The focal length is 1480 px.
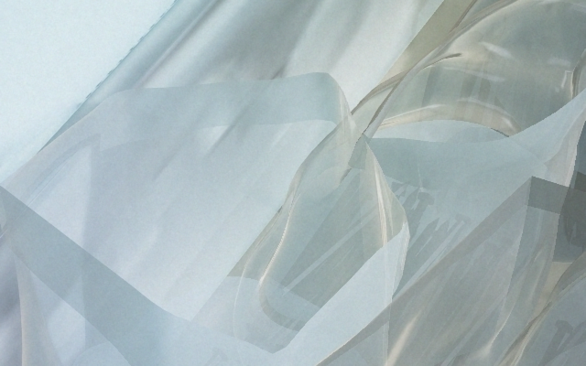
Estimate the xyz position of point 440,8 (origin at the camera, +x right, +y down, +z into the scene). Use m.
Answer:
(0.058, -0.068, 0.579)

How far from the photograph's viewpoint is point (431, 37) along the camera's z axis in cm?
57.1

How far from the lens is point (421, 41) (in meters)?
0.57

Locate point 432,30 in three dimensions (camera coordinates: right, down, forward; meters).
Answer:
(0.054, -0.059, 0.573)

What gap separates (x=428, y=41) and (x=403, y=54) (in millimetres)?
12

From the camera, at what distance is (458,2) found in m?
0.58

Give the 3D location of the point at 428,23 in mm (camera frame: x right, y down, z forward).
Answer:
(53, -62, 575)

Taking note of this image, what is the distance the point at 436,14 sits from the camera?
57.7cm

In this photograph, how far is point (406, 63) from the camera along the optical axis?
0.56 metres

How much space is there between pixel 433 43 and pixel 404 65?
0.02 meters

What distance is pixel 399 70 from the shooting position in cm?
56.2

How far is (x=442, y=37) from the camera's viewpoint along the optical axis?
57.1 centimetres

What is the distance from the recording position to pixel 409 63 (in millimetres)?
564

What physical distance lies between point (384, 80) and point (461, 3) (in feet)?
0.16

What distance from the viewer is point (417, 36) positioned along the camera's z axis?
57.1 centimetres
